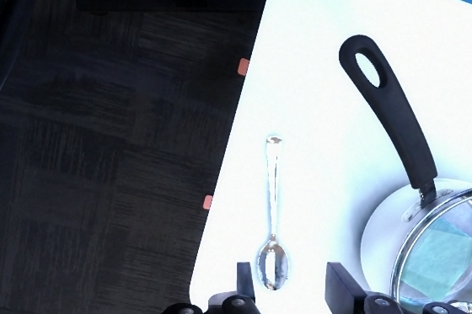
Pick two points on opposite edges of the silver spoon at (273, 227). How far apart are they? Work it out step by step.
Physical span ≈ 17.3 cm
Edge pixels: (273, 136), (273, 290)
Apparent span = 290 - 136 = 154 px
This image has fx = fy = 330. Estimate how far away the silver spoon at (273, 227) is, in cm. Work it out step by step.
Distance = focal length * physical span / apparent span = 330 * 17.3 / 154 = 37.1 cm
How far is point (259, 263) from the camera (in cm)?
36.8
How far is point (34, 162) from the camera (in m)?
0.961
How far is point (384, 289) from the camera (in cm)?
30.6
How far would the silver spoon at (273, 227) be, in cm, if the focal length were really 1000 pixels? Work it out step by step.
Distance = focal length * physical span / apparent span = 1000 * 17.3 / 154 = 112.3 cm
